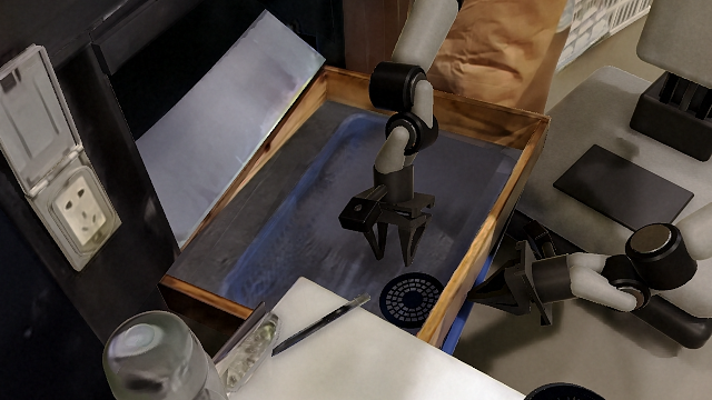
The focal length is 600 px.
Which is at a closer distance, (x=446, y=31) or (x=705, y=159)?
(x=446, y=31)

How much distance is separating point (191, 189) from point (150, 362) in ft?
1.67

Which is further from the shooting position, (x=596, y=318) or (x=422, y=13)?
(x=596, y=318)

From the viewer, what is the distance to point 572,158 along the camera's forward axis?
1147 millimetres

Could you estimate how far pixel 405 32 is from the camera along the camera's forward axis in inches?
31.41

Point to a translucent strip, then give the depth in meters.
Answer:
(260, 340), 0.665 meters

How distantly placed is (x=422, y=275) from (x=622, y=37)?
4.067ft

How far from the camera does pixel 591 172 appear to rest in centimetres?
110.9

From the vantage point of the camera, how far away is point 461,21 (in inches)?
46.56

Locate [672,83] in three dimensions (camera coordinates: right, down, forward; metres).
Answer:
(0.573, -0.210, 1.081)

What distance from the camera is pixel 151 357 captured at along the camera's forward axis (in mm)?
397

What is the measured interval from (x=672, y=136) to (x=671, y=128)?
0.02 m

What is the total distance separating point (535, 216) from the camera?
112.1 cm

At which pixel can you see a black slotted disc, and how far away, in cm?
[416, 299], 87.7 cm

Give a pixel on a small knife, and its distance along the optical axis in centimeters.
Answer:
[316,325], 68.3 centimeters

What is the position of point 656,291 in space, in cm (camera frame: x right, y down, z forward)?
(36.8, 11.2, 73.0)

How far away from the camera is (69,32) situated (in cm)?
53.6

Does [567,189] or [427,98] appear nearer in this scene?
[427,98]

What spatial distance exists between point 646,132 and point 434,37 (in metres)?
0.61

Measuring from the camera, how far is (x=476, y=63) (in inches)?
49.68
